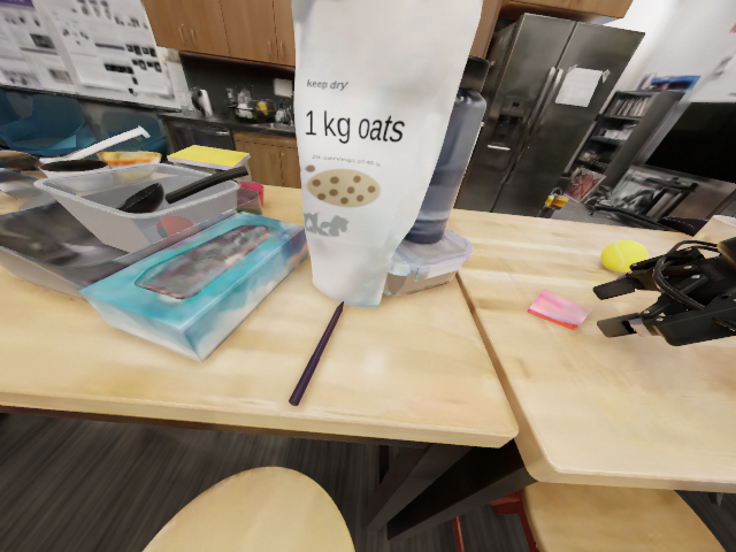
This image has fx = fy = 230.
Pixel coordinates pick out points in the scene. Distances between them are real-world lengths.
Input: distance between the spot at pixel x=315, y=0 and the spot at pixel x=382, y=470?
Output: About 94.5 cm apart.
Input: Is the flat blue box at pixel x=185, y=321 set back farther from the camera than the pink sticky notes at pixel x=575, y=313? Yes or no?
Output: No.
Input: How far does the camera sit from the spot at pixel x=315, y=0?
Output: 17.8 cm or so.
